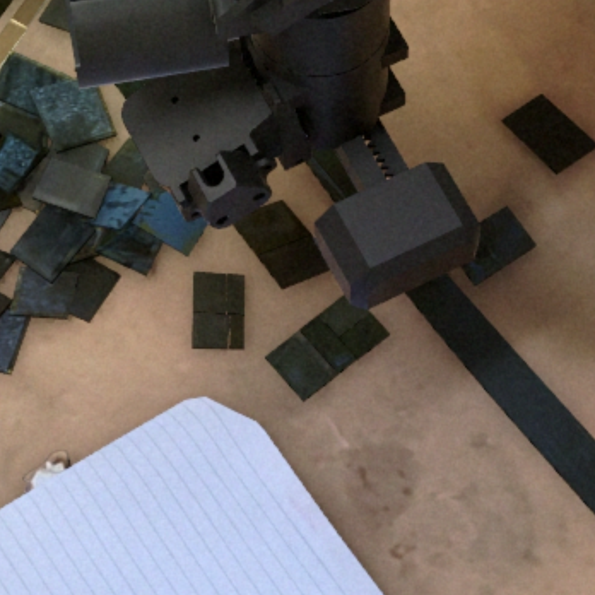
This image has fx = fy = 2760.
line length the spot at (194, 96) to the flat tan strip near (0, 45) (metres):
0.24
camera depth of the flat tan strip near (0, 45) (metres):
1.36
the spot at (349, 318) ↔ the spot at (450, 447) distance (metres):
0.08
the spot at (349, 318) observed depth (metres):
1.30
